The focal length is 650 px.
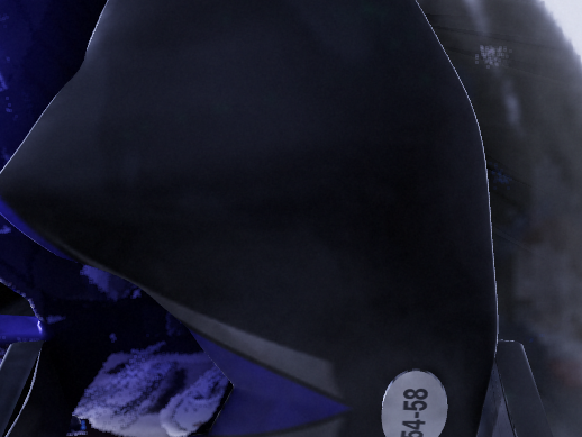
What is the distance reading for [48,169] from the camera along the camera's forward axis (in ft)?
0.369

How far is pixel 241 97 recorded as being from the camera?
104 millimetres

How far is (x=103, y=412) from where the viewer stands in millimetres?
134

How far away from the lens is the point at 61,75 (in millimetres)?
116

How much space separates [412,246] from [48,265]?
6.6 centimetres

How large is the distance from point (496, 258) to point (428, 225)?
4.2cm

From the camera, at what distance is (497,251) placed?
0.435ft

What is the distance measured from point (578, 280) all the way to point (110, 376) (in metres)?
0.089

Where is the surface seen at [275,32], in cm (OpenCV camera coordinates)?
(-0.2, -3.0, 10.4)

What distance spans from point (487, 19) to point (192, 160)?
0.195 feet

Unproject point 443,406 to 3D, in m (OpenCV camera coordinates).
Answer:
(0.028, 0.034, 0.117)

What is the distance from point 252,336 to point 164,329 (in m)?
0.018

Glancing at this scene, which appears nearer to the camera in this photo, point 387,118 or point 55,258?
point 387,118

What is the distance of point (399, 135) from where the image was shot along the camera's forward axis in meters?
0.095

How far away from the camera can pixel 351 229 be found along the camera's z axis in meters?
0.101

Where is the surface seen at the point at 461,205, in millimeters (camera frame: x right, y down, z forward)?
(26, -2, 97)

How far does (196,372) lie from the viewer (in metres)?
0.128

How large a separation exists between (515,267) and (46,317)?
0.299 ft

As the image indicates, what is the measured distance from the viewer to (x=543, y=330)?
12.5 cm

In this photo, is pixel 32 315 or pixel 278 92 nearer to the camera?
pixel 278 92
